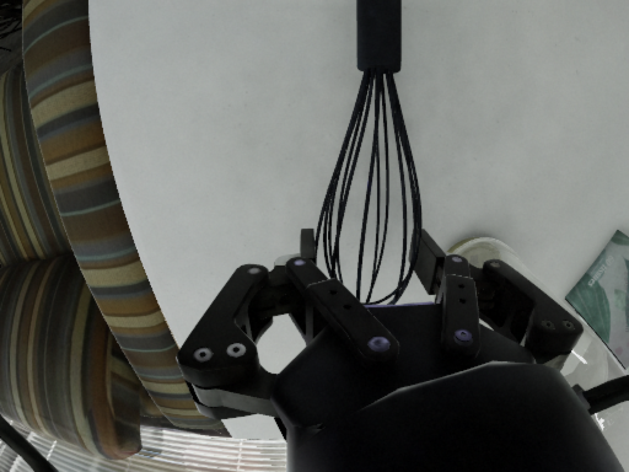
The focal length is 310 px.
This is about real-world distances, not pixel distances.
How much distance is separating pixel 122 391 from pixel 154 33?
1.545ft

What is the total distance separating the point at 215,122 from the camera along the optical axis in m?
0.192

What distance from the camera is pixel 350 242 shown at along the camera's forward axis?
237 millimetres

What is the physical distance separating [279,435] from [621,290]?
0.479m

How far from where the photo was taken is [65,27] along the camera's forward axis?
0.599 feet

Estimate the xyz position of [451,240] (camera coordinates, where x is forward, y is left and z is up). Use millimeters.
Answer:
(240, -115, -4)

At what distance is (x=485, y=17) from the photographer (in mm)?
159

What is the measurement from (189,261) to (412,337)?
0.667 feet

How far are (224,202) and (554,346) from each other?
0.215 m

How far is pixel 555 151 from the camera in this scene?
0.671 ft

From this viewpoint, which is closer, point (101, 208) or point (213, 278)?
point (213, 278)

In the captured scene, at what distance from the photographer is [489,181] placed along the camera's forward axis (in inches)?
8.54

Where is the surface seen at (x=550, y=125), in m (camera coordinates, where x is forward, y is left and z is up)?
(0.195, -0.202, 0.094)

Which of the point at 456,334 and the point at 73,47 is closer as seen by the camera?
the point at 456,334

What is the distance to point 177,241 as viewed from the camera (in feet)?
0.758

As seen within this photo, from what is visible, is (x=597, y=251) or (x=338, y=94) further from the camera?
(x=597, y=251)

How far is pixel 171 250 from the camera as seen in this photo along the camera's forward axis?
0.769 feet

